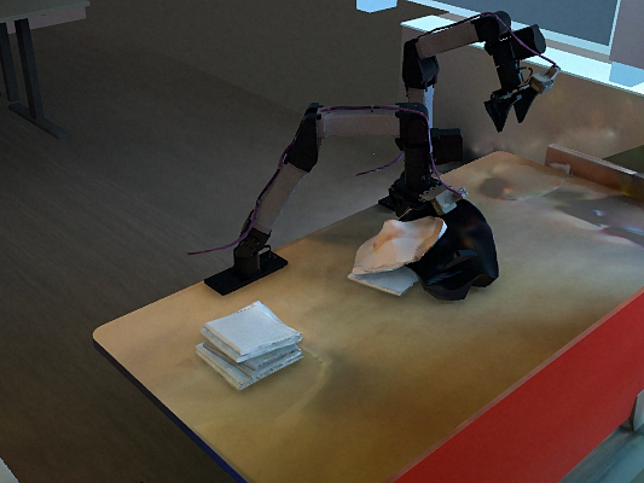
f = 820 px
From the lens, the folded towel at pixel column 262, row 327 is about 6 ft away.
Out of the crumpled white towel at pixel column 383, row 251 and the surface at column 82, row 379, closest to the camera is the crumpled white towel at pixel column 383, row 251.
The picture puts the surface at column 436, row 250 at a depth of 6 ft.
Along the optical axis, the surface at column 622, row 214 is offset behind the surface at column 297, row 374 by 2 ft.
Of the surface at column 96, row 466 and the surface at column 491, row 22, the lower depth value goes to the surface at column 491, row 22.
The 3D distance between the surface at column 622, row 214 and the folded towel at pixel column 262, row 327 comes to 4 ft.
